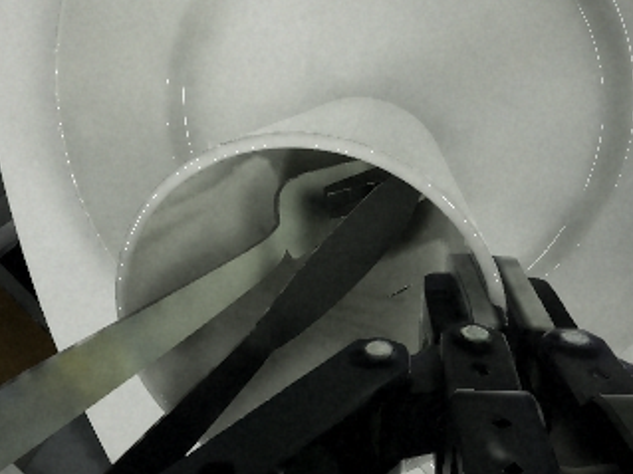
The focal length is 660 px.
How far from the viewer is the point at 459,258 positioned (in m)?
0.16

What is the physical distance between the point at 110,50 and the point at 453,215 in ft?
0.56

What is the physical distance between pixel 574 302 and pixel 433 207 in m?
0.08

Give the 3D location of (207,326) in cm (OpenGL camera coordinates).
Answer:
(-3.0, -2.5, -18.4)

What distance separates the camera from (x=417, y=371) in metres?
0.12

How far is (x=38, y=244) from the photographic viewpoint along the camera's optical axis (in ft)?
1.05

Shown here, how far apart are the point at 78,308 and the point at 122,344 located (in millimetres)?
196

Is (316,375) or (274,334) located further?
(274,334)

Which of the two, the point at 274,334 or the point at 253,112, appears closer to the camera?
the point at 274,334

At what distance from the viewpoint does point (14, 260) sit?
28.25 inches

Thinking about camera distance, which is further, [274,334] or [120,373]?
[274,334]

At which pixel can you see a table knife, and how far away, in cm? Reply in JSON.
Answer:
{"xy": [360, 244], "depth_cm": 20.2}

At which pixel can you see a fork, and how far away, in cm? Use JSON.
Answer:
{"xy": [18, 401], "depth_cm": 13.3}

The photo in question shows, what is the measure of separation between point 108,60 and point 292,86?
0.07m

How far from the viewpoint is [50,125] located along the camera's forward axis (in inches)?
11.52

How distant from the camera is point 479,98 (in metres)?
0.25

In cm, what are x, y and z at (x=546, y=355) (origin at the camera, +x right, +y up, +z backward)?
(4.1, -2.1, -11.8)

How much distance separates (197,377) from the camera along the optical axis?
172 mm

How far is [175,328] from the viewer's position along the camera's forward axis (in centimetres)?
16.1
